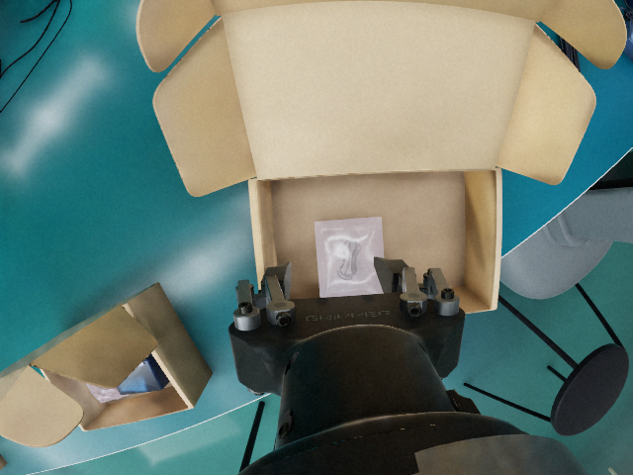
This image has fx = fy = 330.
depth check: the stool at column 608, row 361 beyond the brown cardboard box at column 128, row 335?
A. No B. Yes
B. Yes
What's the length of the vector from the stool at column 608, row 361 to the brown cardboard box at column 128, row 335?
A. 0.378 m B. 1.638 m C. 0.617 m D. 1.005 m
D. 1.005 m
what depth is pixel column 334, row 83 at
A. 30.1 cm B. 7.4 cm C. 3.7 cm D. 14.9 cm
D. 14.9 cm
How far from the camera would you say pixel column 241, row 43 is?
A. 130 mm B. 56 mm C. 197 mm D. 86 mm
A. 130 mm
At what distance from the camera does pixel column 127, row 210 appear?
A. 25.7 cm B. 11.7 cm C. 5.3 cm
A. 25.7 cm
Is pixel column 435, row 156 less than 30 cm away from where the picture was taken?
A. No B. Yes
B. Yes
